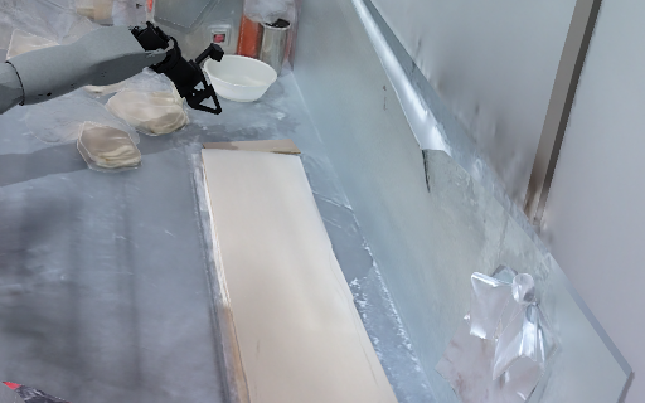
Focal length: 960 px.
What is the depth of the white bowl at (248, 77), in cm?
263.6
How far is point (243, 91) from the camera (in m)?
2.539
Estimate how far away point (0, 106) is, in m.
1.892
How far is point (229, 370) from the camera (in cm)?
158.4
